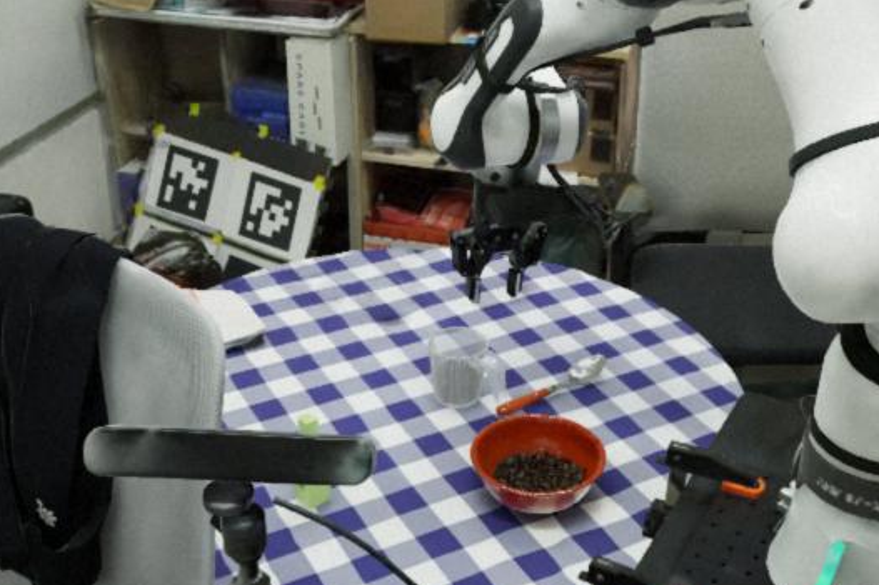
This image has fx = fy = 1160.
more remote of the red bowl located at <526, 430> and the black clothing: red bowl
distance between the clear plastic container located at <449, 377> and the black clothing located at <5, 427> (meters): 0.6
